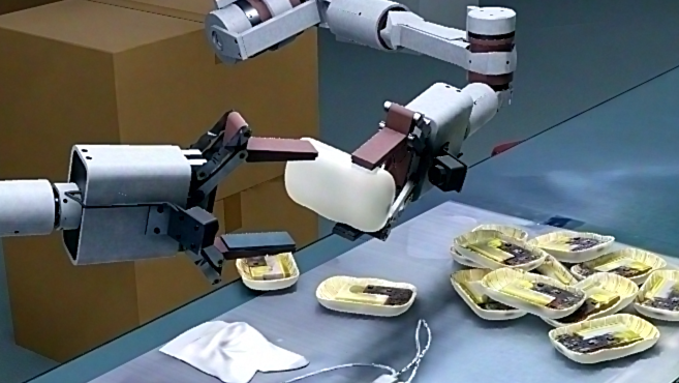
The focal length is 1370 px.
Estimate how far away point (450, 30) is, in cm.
141.5
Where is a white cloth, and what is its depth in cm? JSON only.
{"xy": [237, 353], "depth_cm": 127.2}
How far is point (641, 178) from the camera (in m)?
1.678
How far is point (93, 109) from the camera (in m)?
2.564
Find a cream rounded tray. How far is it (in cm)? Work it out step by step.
Location: (346, 189)
Opposite edges: (287, 164), (390, 209)
Size in the image = sqrt((390 - 287)^2 + (209 - 164)^2) = 112 px
True size: about 9.4 cm
Distance from the camera = focal length * true size / size in the image = 1370 * 9.4 / 112 = 115.0 cm
